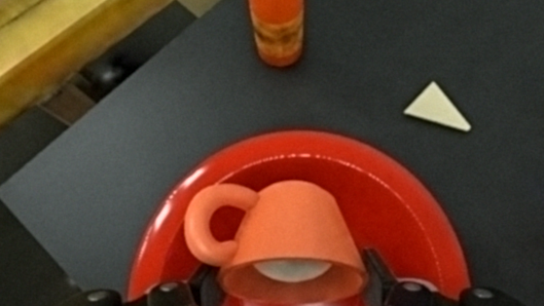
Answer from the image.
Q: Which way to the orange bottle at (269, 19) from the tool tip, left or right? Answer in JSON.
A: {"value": "left"}
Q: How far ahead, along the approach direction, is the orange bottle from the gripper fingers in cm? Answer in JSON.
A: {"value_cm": 7.6}
